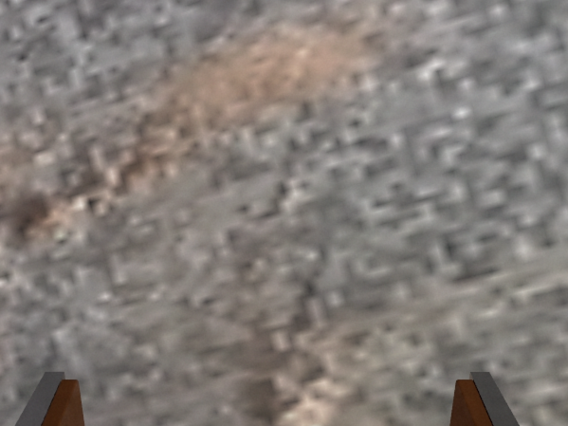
[request] point (x=485, y=398) further than 30 centimeters from cam
Return a boolean.
[reply] False
[request] distance camera point (x=52, y=387)
I need it in cm.
[reply] 13.0 centimeters.
[request] How far is point (x=477, y=397) from me, looking through this camera? I need it in cm.
[reply] 13.0 centimeters.
[request] Along the viewing direction, how far away is point (x=64, y=412)? I need it in cm.
[reply] 12.4 centimeters.
[request] Would you say point (x=490, y=385) sits under 7 centimeters away from the camera? Return a boolean.
[reply] False
